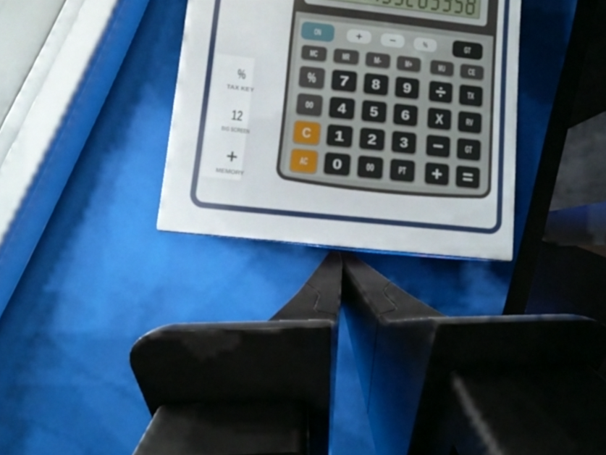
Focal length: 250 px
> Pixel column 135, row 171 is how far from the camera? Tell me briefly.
Approximately 14.6 cm.
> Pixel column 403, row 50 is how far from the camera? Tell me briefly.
The camera is 9.6 cm from pixel column 403, row 50.
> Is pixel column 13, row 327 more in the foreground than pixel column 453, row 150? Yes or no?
No
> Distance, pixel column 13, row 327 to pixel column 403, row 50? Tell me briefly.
It comes to 22.5 cm.
